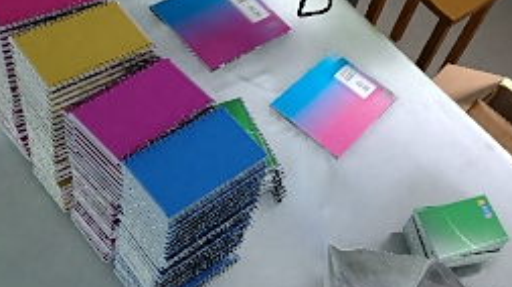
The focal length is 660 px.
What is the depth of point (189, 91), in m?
0.743
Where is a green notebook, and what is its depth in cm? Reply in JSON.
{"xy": [446, 235], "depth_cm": 98.6}
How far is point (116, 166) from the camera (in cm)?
68.3
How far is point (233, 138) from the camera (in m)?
0.714
